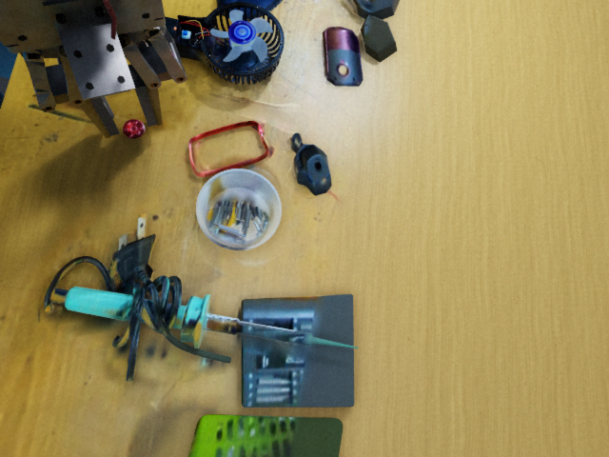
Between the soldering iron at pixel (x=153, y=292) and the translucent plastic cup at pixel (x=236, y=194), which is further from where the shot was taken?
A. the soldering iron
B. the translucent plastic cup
B. the translucent plastic cup
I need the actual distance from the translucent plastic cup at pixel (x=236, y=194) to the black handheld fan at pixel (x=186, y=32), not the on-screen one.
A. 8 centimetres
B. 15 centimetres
B. 15 centimetres
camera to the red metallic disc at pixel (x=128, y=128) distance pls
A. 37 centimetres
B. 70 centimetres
A. 37 centimetres
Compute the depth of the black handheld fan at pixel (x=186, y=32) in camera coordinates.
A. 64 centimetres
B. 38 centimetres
B. 38 centimetres
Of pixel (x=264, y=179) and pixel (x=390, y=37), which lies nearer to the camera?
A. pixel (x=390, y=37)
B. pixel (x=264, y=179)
B. pixel (x=264, y=179)
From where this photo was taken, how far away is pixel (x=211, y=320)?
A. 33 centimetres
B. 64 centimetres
A. 33 centimetres
